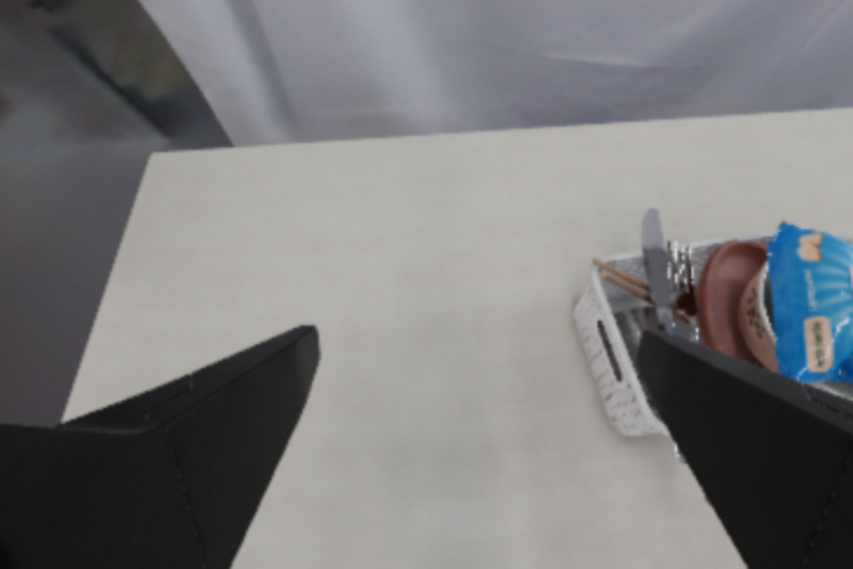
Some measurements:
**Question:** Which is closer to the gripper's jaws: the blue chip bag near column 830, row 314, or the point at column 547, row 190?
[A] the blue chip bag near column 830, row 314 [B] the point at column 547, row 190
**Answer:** A

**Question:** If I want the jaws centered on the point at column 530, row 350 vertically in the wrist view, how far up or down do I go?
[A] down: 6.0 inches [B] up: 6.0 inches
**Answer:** A

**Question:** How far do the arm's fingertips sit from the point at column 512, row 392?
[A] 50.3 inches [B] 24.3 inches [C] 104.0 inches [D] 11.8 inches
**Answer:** D

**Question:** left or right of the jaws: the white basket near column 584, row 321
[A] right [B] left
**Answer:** A

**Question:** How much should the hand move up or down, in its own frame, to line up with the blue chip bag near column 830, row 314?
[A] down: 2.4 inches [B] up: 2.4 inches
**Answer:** A

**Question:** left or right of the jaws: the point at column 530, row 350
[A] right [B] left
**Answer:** A

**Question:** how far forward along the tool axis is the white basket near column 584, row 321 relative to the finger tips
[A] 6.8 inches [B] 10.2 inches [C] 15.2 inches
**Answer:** B

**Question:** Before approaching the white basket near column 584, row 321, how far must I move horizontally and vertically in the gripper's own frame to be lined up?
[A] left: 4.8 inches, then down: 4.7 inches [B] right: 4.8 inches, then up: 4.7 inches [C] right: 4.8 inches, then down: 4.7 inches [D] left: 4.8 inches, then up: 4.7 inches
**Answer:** C

